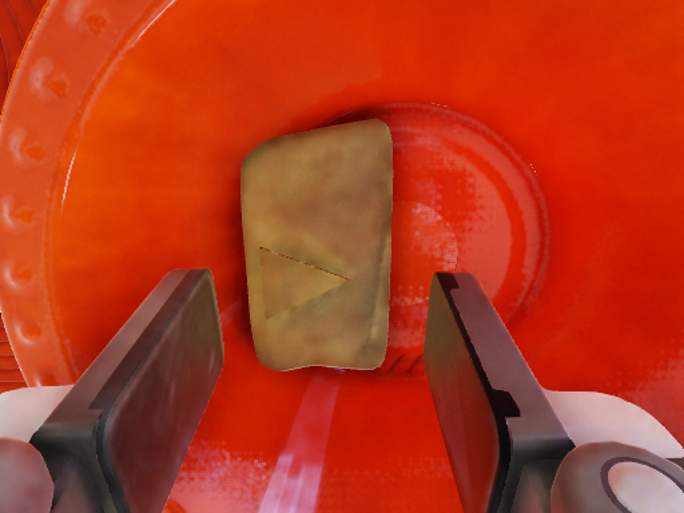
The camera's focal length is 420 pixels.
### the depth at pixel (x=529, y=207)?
0.108 m

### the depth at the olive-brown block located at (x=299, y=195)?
0.099 m

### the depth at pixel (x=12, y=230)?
0.065 m

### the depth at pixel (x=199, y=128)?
0.077 m

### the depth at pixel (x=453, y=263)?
0.113 m

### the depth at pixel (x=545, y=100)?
0.083 m

